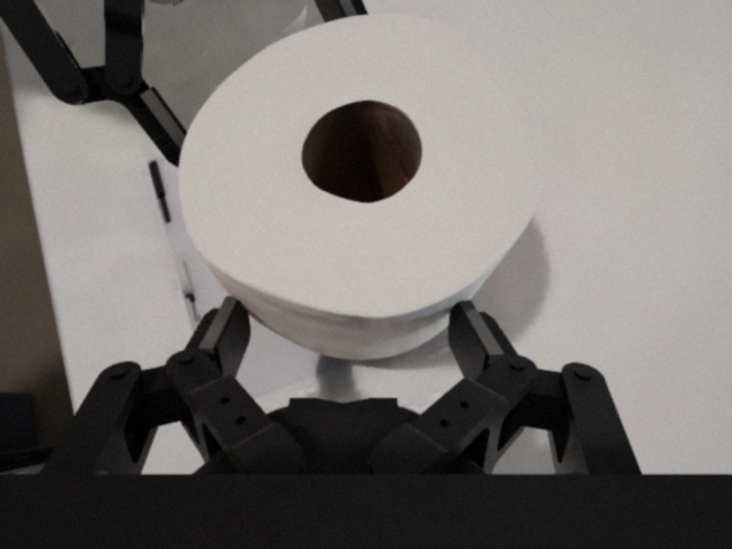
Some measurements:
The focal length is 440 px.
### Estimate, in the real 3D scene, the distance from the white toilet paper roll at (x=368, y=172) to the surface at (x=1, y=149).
About 1340 millimeters.

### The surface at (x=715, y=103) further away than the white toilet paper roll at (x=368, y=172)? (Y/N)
Y.

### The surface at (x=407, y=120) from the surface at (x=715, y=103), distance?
About 297 millimeters.

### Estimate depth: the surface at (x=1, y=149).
About 1137 millimeters.

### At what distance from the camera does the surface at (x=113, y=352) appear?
About 270 millimeters.

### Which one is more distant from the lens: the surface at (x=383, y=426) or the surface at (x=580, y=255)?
The surface at (x=580, y=255).

